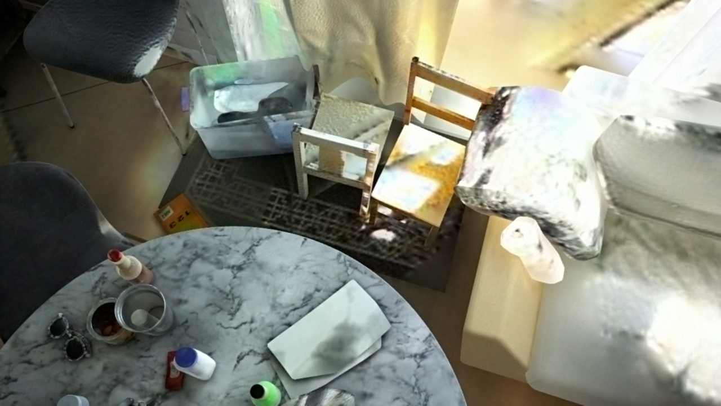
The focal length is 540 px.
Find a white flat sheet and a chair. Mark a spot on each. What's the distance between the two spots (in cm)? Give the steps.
White flat sheet: pixel (318, 343), depth ≈ 114.2 cm
Chair: pixel (119, 32), depth ≈ 179.9 cm
Gap in the image plane ≈ 111.7 cm
Depth gap = 179.9 − 114.2 = 65.7 cm
Distance = √(gap in the image plane² + depth gap²) = √(111.7² + 65.7²) = 129.6 cm
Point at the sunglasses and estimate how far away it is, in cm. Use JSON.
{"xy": [70, 347], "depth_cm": 111.4}
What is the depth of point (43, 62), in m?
1.760
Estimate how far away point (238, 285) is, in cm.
119.7
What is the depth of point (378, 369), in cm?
114.0
